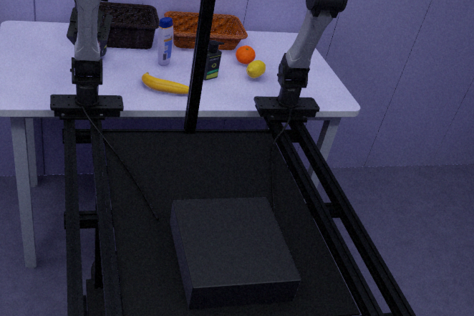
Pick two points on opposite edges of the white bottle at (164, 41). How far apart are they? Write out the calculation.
True span ≈ 16.5 cm
Endpoints: (164, 65), (166, 17)
Span in pixels = sqrt((166 - 164)^2 + (65 - 17)^2) = 48 px
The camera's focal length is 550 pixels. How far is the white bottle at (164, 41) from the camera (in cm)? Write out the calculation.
Distance = focal length * true span / span in pixels = 550 * 16.5 / 48 = 189.1 cm
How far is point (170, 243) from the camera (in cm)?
125.6
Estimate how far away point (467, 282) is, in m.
2.382
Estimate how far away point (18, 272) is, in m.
2.069
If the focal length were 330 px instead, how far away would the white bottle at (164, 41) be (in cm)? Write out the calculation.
Distance = focal length * true span / span in pixels = 330 * 16.5 / 48 = 113.4 cm
